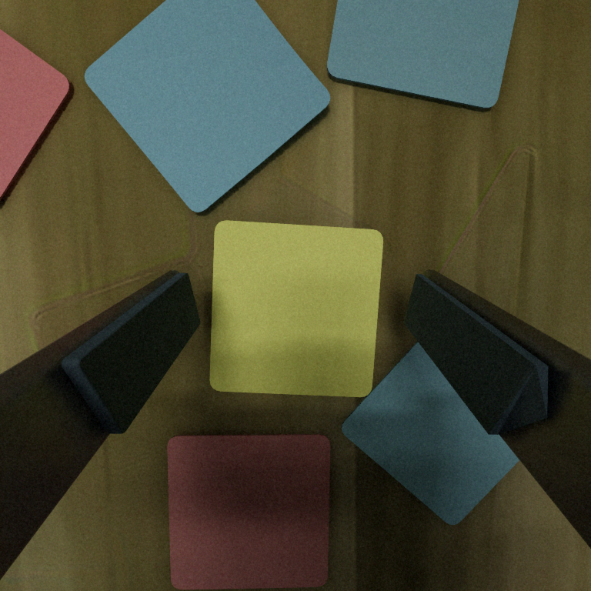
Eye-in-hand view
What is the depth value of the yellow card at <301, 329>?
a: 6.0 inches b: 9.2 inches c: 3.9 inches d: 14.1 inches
c

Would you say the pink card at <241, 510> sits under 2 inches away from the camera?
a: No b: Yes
a

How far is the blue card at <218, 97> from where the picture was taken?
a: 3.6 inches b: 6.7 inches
a

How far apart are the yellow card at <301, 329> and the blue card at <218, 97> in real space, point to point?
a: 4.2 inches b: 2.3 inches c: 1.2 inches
a

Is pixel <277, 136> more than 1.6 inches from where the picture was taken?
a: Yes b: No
a

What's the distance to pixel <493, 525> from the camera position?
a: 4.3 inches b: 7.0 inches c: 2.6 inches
a

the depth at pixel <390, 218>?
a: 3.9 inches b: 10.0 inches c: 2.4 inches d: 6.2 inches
a

